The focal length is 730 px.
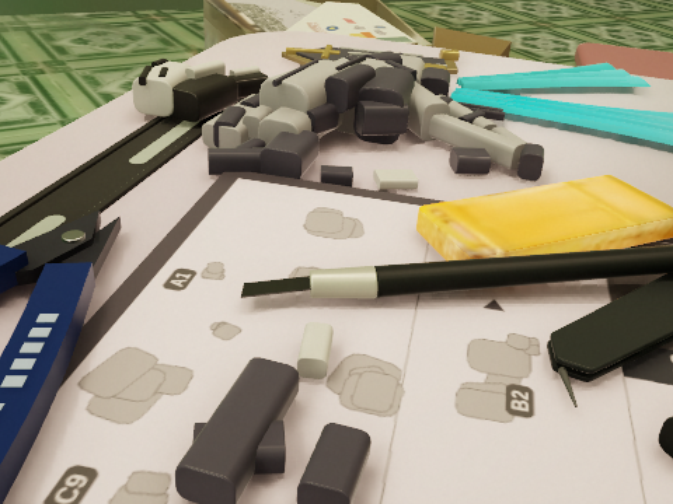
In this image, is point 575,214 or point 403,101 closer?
point 575,214

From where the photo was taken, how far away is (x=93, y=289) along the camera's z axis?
0.191 metres

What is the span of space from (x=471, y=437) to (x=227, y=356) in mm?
59

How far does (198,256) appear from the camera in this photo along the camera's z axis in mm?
210

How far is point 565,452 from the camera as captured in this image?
5.97 inches

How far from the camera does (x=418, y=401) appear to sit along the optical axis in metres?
0.163

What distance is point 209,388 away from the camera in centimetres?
16.2

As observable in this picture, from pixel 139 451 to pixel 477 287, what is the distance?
0.322 ft

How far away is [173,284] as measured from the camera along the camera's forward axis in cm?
19.7

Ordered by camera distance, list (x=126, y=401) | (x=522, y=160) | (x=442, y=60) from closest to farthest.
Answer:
(x=126, y=401), (x=522, y=160), (x=442, y=60)

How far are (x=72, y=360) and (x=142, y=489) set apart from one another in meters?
0.044

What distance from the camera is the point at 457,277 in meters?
0.194

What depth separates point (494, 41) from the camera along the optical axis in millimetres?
1135

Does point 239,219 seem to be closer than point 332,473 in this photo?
No

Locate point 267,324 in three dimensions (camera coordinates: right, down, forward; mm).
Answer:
(-18, 18, 184)

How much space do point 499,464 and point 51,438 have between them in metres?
0.091

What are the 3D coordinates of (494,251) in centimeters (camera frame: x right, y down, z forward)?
(4.5, 0.0, 20.6)
